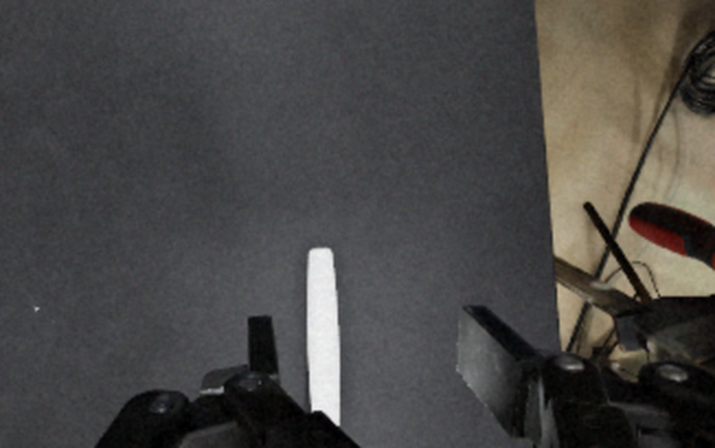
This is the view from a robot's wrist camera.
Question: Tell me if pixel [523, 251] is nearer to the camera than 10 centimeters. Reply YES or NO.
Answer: NO.

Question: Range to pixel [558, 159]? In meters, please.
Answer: About 1.071 meters.

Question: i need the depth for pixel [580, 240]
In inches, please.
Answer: About 44.3 inches.

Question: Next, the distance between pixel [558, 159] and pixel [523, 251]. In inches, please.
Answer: About 34.5 inches.

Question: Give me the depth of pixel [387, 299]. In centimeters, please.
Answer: About 24.1 centimeters.

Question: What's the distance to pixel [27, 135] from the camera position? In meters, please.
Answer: About 0.192 meters.

